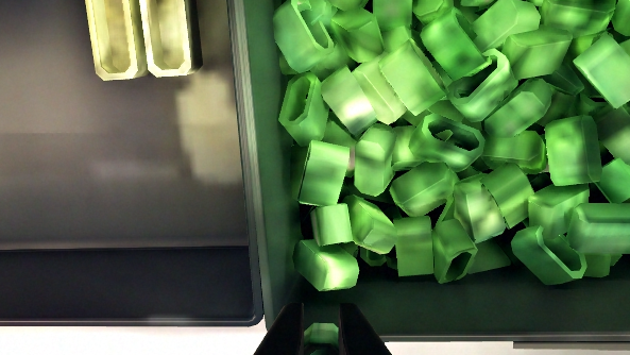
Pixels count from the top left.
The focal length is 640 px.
Looking through the camera, the pale yellow plastic housing at column 163, row 7 is about 6 inches away.
Looking through the camera, point column 206, row 6 is about 6 inches away.
Looking through the camera, point column 611, row 112 is about 6 inches away.
Looking through the camera, point column 562, row 125 is about 6 inches away.
Looking through the camera, point column 220, row 244 is about 7 inches away.
Looking through the camera, point column 102, row 2 is about 6 inches away.
The pale yellow plastic housing at column 163, row 7 and point column 545, row 182 are 4 inches apart.
From point column 102, row 2 to point column 564, row 283 it is 5 inches.
